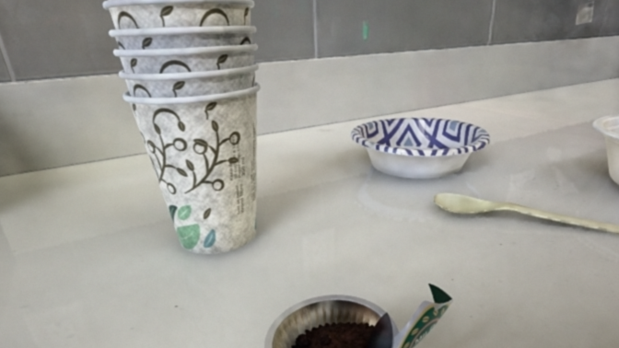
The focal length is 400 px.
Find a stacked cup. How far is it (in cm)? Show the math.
Position in the image: (240, 81)
Opposite edges: (127, 85), (255, 78)
Size in pixels = √((255 − 127)² + (85 − 78)²) = 128 px
Physical size ≈ 7.8 cm
Depth = focal length × physical size / size in pixels = 400 × 7.8 / 128 = 24.4 cm
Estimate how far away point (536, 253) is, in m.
0.281
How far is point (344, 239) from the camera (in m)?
0.308
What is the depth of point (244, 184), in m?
0.282
